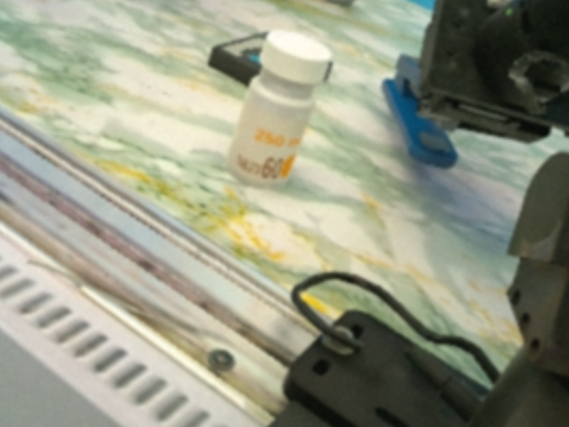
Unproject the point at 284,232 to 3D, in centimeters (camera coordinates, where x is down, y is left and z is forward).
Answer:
(1.1, 0.1, 42.5)

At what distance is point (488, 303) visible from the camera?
0.432 meters

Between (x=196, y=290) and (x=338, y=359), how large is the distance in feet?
0.261

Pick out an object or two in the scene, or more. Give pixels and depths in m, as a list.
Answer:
- white bottle [278,127]: 0.435 m

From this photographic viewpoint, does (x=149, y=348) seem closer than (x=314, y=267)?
Yes

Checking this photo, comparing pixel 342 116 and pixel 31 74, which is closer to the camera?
pixel 31 74

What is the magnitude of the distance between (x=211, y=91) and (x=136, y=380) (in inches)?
12.45

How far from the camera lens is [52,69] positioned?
0.507m

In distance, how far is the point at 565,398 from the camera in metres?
0.245

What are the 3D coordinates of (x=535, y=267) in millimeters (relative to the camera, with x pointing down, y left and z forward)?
(18, -84, 258)

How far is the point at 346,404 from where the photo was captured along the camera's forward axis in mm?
291

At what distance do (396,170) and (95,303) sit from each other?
0.946 ft

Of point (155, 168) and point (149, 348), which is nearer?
point (149, 348)

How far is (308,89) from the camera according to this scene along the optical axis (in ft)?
1.416

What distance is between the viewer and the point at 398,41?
2.736 feet

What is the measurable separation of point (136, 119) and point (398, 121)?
19.5 centimetres

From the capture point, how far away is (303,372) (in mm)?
298

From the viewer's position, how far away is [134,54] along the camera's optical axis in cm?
57.4
